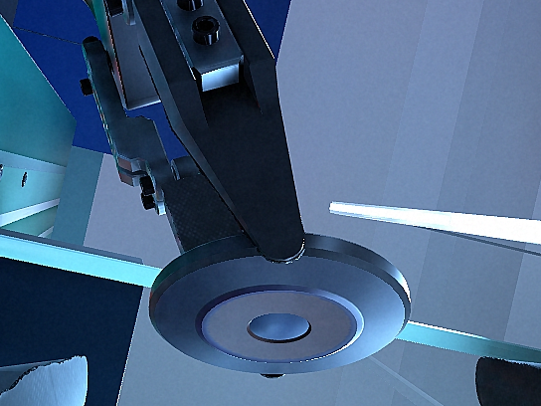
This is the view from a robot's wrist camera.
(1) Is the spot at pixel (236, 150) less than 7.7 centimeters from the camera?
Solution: no
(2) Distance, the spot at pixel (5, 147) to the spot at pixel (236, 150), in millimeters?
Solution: 1986 millimeters
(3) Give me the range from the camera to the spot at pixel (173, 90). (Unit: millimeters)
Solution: 136 millimeters
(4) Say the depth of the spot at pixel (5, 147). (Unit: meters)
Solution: 1.996 meters
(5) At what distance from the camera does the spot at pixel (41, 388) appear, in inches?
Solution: 4.0 inches
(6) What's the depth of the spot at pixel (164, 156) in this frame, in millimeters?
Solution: 209 millimeters
